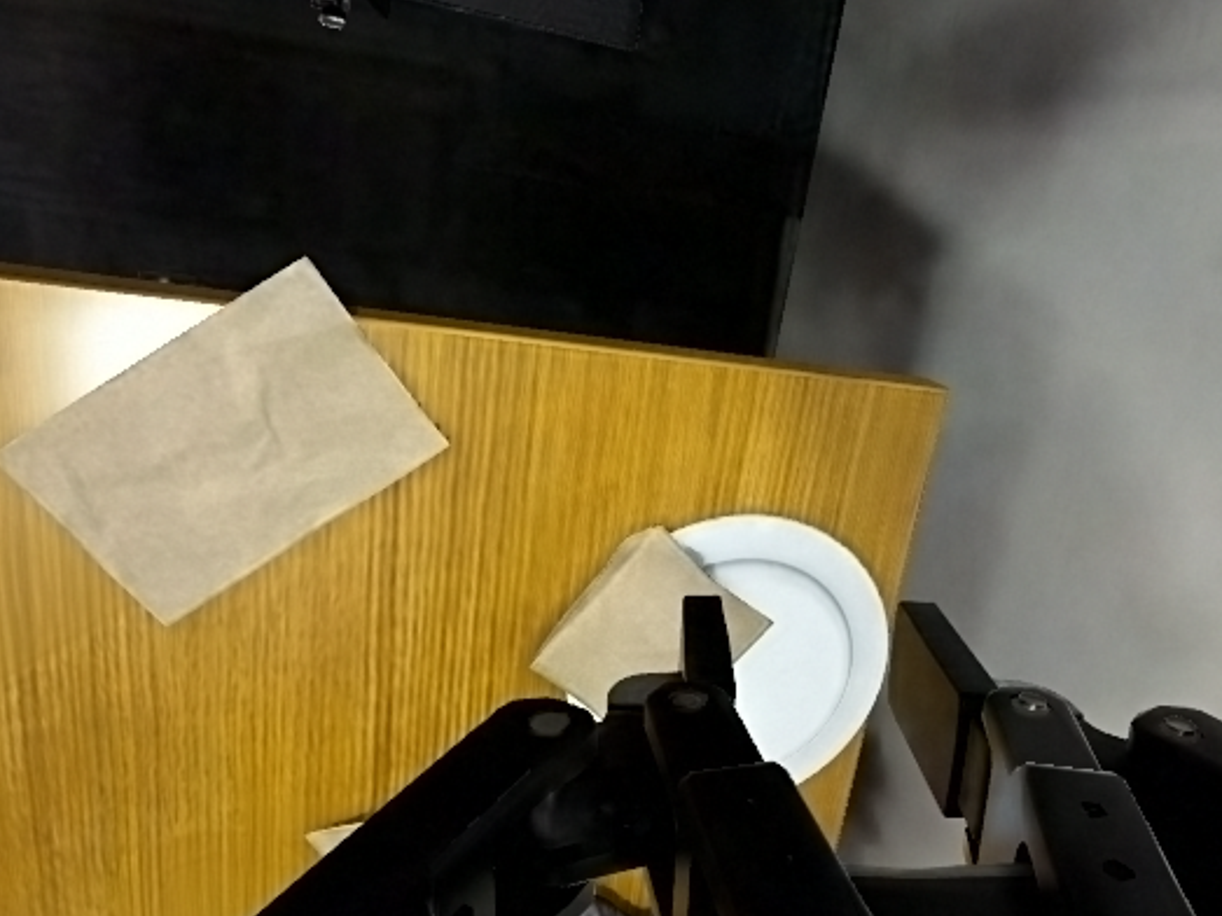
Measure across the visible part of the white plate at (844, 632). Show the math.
True size ≈ 8.8 cm
Edges: (743, 655), (882, 602)
Size in pixels = √((882 − 743)² + (655 − 602)²) = 149 px
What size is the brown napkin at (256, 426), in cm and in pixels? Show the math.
True size ≈ 16.1 cm
Edges: (77, 542), (375, 351)
Size in pixels = √((375 − 77)² + (542 − 351)²) = 354 px
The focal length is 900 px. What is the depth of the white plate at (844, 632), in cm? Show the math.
Depth = focal length × true size / size in pixels = 900 × 8.8 / 149 = 53.2 cm
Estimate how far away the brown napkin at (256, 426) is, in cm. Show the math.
Depth = focal length × true size / size in pixels = 900 × 16.1 / 354 = 40.9 cm
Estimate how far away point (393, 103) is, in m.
1.060
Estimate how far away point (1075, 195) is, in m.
0.656
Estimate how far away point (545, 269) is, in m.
1.162
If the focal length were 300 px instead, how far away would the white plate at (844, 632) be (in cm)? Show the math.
Depth = focal length × true size / size in pixels = 300 × 8.8 / 149 = 17.7 cm
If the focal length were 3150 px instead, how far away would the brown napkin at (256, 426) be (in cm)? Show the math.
Depth = focal length × true size / size in pixels = 3150 × 16.1 / 354 = 143.3 cm
